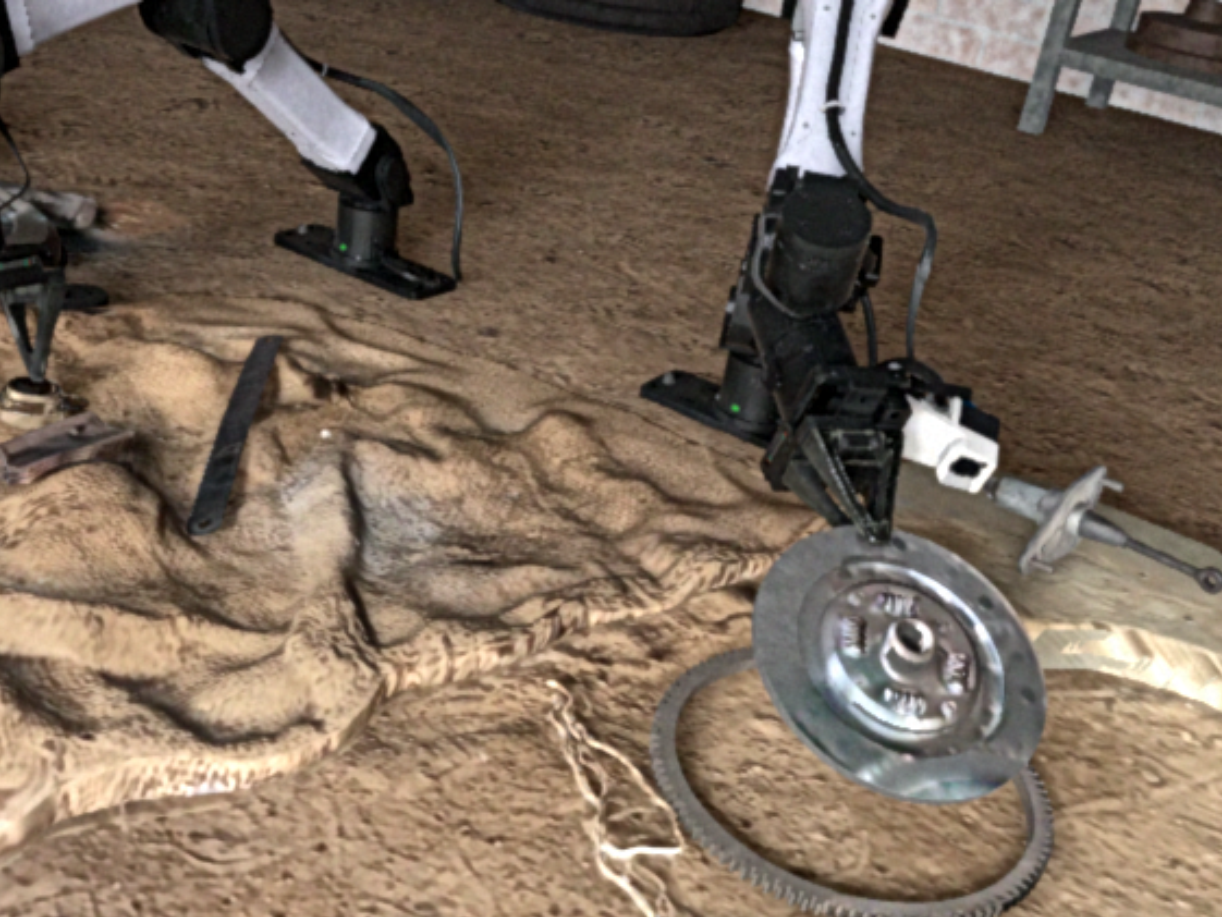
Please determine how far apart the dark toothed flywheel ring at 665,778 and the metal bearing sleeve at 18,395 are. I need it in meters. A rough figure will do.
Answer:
0.59 metres
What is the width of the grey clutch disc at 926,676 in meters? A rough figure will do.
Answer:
0.18 metres
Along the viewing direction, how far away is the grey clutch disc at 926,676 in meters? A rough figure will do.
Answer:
0.84 metres
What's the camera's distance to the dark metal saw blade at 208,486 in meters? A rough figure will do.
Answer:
1.09 metres
